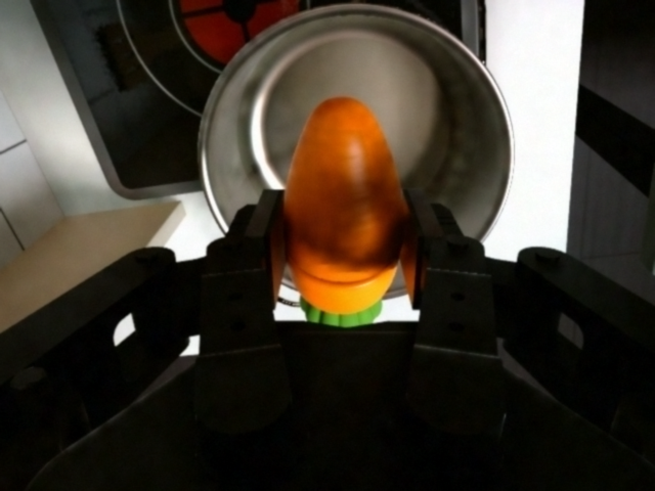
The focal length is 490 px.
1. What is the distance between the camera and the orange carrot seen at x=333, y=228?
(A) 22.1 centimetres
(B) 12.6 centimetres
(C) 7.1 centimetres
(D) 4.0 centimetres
B
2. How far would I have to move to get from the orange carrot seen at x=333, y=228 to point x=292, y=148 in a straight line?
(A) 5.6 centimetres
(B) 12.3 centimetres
B
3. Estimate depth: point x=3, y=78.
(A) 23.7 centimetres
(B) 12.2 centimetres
A
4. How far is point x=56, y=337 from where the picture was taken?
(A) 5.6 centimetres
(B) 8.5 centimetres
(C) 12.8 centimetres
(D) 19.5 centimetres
B
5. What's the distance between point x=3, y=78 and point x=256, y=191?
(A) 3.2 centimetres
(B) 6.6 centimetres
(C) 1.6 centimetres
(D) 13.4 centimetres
D
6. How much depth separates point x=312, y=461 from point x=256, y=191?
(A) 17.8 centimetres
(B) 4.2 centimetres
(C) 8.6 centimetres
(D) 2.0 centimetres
A
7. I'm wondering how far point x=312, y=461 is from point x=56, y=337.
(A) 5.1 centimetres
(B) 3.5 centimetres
A
